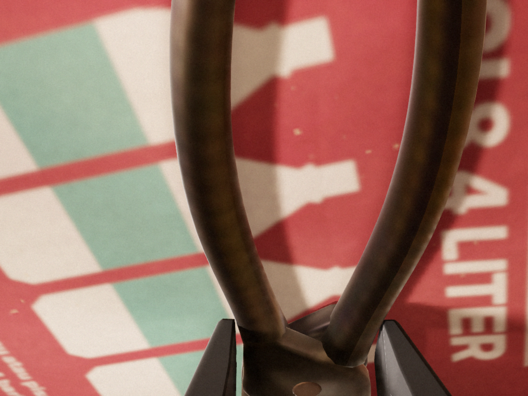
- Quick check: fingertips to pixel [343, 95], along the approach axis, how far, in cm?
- Something like 0.7 cm.
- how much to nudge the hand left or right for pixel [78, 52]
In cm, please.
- Estimate: 3.8 cm to the left.
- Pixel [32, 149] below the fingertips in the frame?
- No.
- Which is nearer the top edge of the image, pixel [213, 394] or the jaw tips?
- The jaw tips are closer to the top edge than pixel [213, 394].
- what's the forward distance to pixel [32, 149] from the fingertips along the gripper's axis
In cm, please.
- Estimated 0.7 cm.
